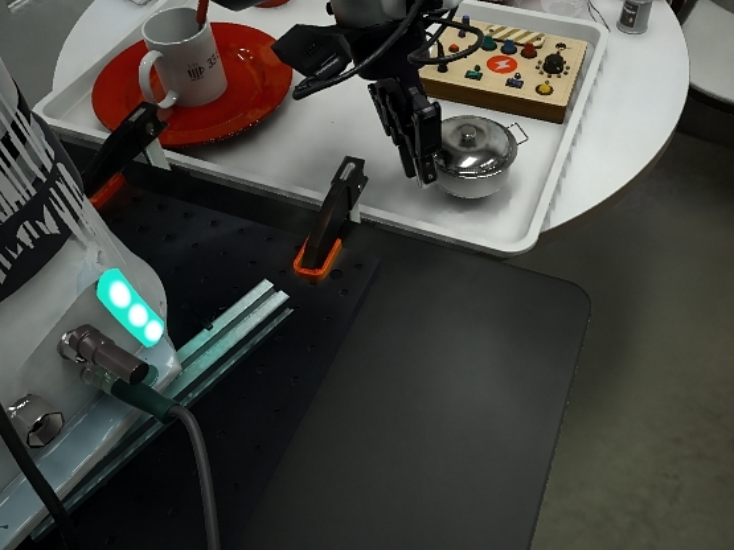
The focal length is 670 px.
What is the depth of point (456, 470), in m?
0.413
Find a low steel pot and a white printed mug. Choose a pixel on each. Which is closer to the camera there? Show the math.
Low steel pot: pixel (480, 185), depth: about 71.0 cm
White printed mug: pixel (187, 73), depth: about 82.8 cm
Depths: 71.0 < 82.8
Closer: low steel pot
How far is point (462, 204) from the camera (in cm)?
75.3
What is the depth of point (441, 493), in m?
0.404
